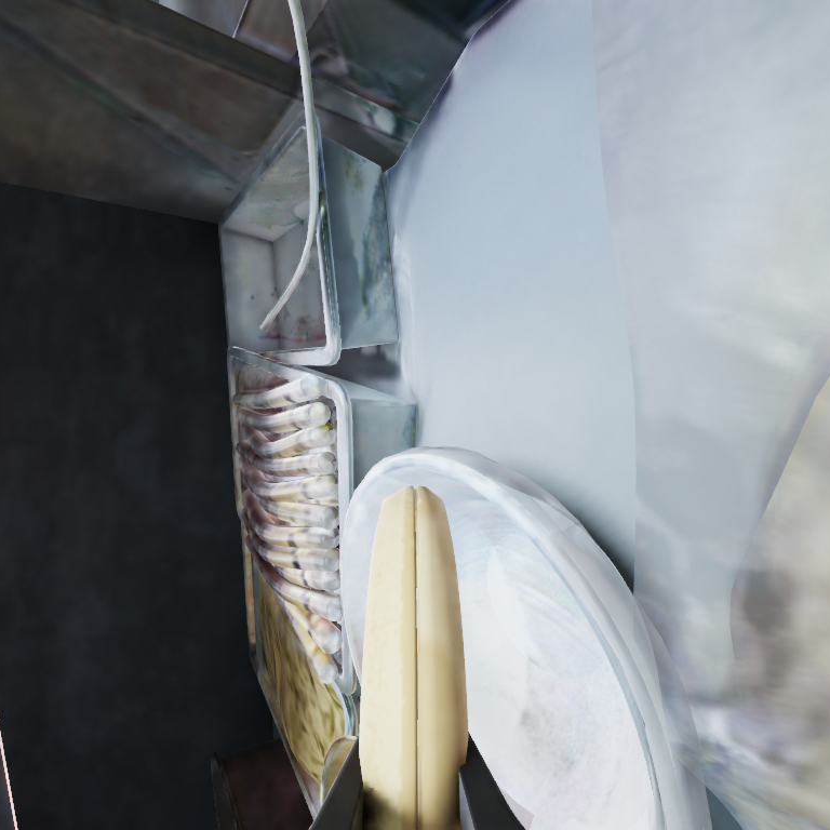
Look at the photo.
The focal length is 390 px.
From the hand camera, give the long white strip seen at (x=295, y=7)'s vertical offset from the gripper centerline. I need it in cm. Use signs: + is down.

-25.1

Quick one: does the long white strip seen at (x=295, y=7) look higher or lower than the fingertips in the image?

higher

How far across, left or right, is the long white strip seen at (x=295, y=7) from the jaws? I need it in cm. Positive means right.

-5.0

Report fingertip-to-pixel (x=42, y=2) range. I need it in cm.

33.7

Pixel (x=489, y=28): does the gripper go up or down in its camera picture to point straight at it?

up

